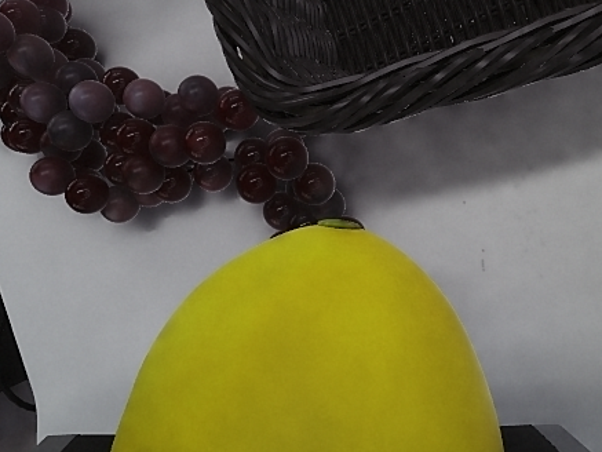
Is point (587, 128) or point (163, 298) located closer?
point (587, 128)

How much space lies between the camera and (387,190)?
216 millimetres

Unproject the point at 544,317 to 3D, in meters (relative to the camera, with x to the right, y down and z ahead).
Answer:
(0.111, 0.041, 0.201)

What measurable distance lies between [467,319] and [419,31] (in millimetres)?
137

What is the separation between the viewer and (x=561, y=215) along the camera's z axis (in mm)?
196

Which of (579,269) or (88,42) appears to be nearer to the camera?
(579,269)

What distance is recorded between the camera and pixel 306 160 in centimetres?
19.3

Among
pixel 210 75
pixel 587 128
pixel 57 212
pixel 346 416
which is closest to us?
pixel 346 416

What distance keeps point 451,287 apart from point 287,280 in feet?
0.548

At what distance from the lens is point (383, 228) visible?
0.713 feet

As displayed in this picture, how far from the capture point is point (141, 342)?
0.257m

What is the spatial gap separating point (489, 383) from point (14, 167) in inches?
11.43

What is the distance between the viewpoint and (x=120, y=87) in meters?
0.217

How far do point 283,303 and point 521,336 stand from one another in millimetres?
182

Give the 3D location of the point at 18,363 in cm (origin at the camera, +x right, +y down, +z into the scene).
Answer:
(-29.3, 14.1, 48.5)

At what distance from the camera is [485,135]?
20.2 centimetres

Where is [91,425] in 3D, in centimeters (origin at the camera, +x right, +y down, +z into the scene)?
(-11.9, 11.3, 26.9)

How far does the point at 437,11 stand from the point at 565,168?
92 mm

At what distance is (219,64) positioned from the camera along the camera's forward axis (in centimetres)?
23.4

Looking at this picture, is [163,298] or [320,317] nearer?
[320,317]

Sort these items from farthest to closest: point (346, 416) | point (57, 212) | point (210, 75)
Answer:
point (57, 212) > point (210, 75) > point (346, 416)

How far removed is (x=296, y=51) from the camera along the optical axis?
0.536 feet
